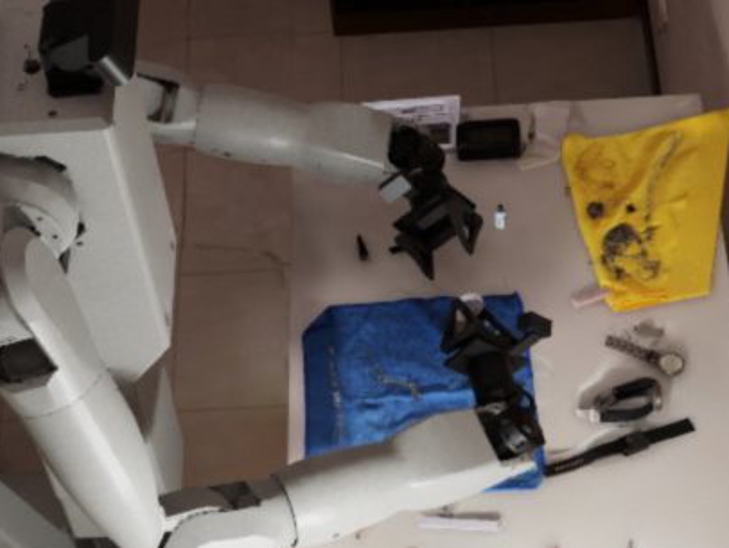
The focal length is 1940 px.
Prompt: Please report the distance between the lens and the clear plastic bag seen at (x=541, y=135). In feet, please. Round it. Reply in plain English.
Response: Its depth is about 10 feet.

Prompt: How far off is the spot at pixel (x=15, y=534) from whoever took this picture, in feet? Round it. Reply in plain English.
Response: It's 10 feet away.

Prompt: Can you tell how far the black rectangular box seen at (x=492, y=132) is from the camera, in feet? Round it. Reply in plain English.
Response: Somewhere near 10 feet.

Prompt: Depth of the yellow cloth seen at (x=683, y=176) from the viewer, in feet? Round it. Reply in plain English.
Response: 10 feet, roughly.

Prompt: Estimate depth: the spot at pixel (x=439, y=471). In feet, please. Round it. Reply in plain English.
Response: I'd estimate 8 feet.

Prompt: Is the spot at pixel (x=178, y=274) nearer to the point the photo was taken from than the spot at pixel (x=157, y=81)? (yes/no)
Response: no

